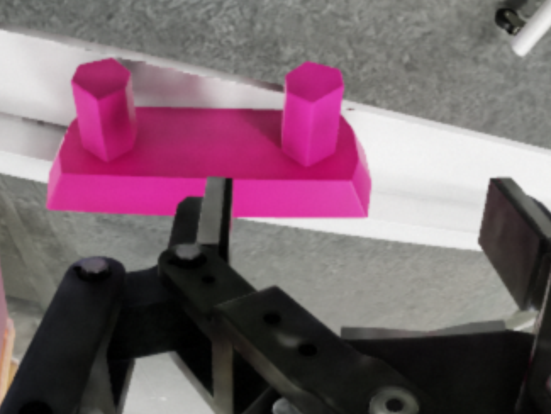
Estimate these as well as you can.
distance from camera to the magenta holder located at (282, 145)? Round it.
approximately 0.26 m
In this picture, how far from the camera is pixel (314, 77)? Round it.
approximately 0.24 m
What distance separates the whiteboard stand located at (448, 172) from the camera? Round it.
approximately 0.34 m
What depth would a depth sensor at the camera report for pixel (321, 27)? Round it.
approximately 1.11 m
Calculate the distance from the magenta holder located at (282, 145) to the whiteboard stand located at (448, 172). Round it.
approximately 0.13 m
Quick one: depth of pixel (92, 292)? Round it.
approximately 0.11 m
Determine whether pixel (43, 394) or pixel (322, 131) is closer to the camera.
pixel (43, 394)
